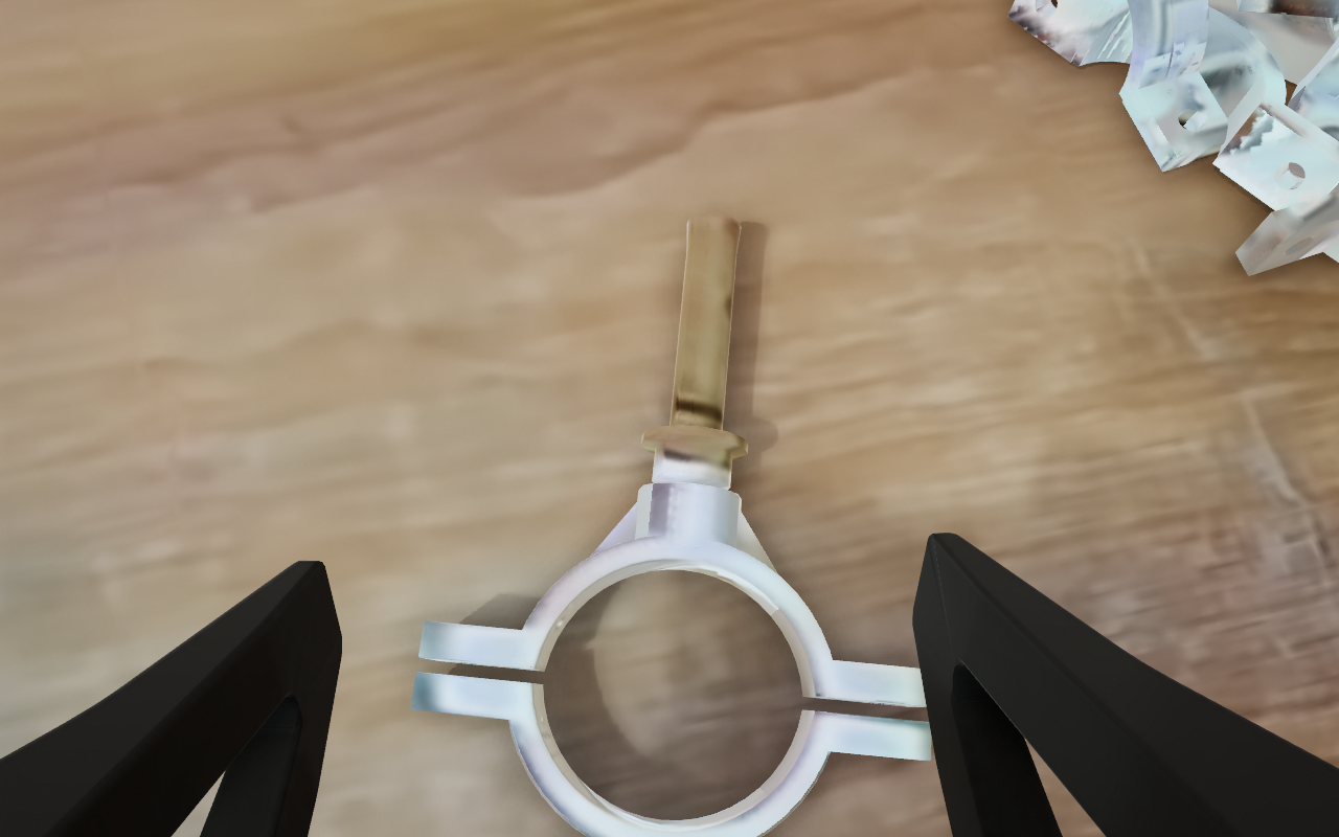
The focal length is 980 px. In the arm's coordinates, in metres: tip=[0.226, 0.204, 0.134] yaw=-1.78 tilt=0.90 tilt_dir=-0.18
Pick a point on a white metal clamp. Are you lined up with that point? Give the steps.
White metal clamp: pixel (677, 539)
Spot straight below the gripper: (645, 647)
Offset right in the image ≈ 0.006 m
Offset up in the image ≈ 0.019 m
Image right, in the arm's axes = (cos(yaw), sin(yaw)) = (cos(-1.78), sin(-1.78)) = (-0.208, -0.978)
Image up, in the arm's axes = (-sin(yaw), cos(yaw)) = (0.978, -0.208)
Move = offset right × image right + offset up × image up = 0.006 × (-0.208, -0.978) + 0.019 × (0.978, -0.208) = (0.017, -0.010) m
Goal = tip + move = (0.226, 0.204) + (0.017, -0.010) = (0.243, 0.194) m
Distance to move = √(0.017² + (-0.010)²) = 0.01972 m
Lined up (within 0.02 m)? 0.01972 < 0.02, so yes
